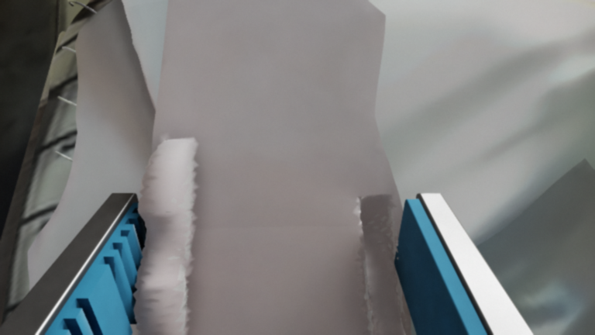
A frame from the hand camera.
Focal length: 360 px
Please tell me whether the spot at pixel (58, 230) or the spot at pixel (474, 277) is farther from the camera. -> the spot at pixel (58, 230)
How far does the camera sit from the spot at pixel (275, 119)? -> 9.6 centimeters, roughly.
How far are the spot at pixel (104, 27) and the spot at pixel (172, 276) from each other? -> My estimate is 11.0 centimeters.
